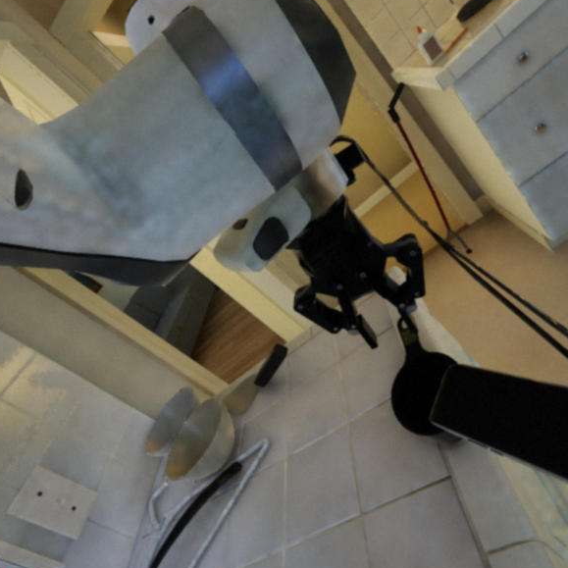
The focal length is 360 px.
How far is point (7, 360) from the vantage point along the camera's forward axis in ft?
2.195

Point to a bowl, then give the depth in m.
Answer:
[187, 456], 0.651 m

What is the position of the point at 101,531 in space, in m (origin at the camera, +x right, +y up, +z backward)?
(-0.312, -0.423, -0.614)

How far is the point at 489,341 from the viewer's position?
1.452 metres

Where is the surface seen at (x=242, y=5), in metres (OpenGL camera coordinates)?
(-0.017, 0.117, -0.150)

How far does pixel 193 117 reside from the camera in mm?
155

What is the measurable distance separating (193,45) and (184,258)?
4.04 inches

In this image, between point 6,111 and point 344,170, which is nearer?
point 6,111

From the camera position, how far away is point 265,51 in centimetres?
14.9

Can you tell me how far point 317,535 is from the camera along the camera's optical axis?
15.49 inches

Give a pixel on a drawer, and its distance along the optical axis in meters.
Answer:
(517,54), 1.091 meters

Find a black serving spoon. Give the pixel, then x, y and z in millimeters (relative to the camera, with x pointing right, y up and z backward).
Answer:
(190,513), at (-138, -339, -531)

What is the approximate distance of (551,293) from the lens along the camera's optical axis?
1387 mm

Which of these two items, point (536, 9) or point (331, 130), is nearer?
point (331, 130)

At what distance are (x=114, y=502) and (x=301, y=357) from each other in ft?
1.423

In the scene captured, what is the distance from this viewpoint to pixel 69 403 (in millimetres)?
704

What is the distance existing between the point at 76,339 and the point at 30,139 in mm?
804

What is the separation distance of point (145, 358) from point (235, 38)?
0.877 metres

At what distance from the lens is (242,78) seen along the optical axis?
151 mm
